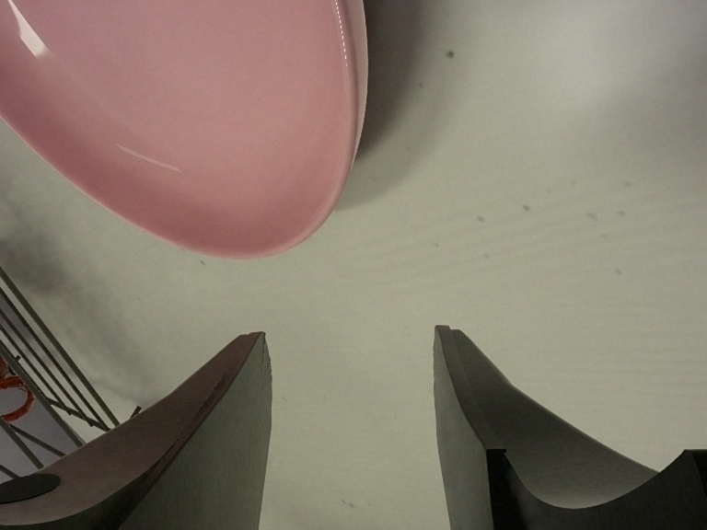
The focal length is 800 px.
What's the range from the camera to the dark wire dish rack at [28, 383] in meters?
0.465
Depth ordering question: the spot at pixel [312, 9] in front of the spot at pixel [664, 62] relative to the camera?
no
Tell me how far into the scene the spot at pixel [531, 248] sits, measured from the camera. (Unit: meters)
0.222
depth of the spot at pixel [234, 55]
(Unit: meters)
0.236
